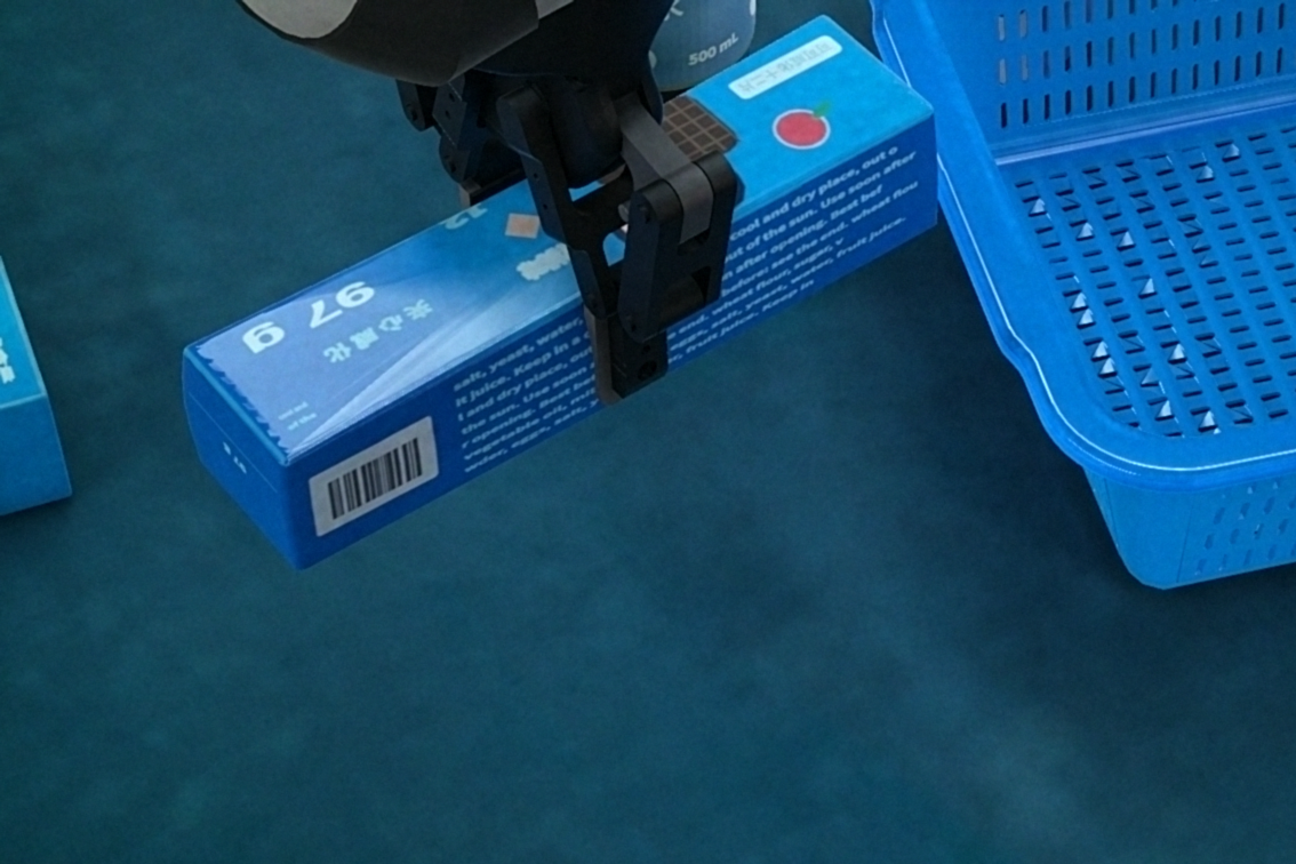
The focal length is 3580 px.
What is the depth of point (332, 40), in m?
0.699
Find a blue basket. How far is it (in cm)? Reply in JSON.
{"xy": [1201, 495], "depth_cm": 104.6}
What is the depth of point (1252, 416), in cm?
115.1
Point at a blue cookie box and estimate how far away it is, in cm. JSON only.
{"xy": [457, 378], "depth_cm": 93.2}
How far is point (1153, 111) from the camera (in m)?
1.232
